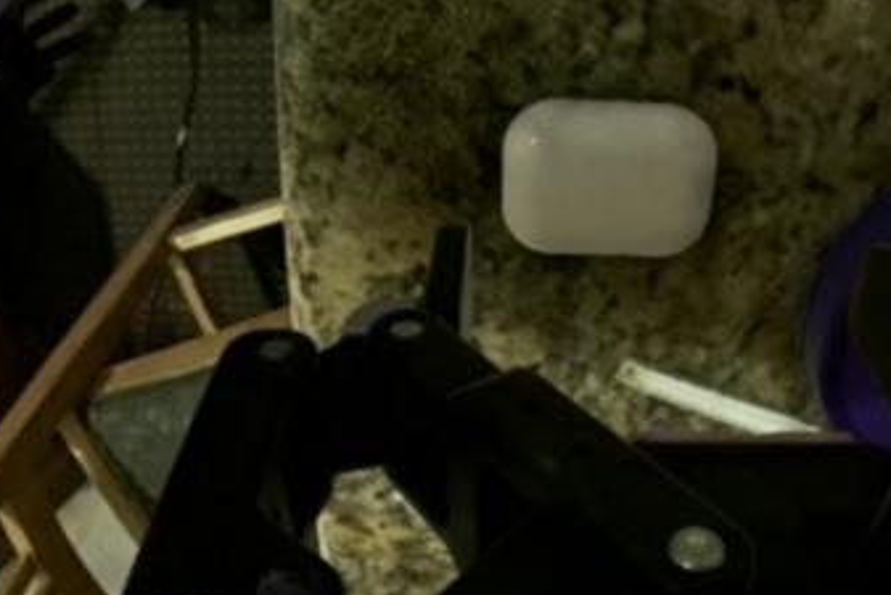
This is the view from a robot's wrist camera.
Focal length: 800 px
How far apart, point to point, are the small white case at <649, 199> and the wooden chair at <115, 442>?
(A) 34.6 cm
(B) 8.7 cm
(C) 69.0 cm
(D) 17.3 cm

C

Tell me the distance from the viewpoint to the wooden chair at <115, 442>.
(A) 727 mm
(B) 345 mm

A

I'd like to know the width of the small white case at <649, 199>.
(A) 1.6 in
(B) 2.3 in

B

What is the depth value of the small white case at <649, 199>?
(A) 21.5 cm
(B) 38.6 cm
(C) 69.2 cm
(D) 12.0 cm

A

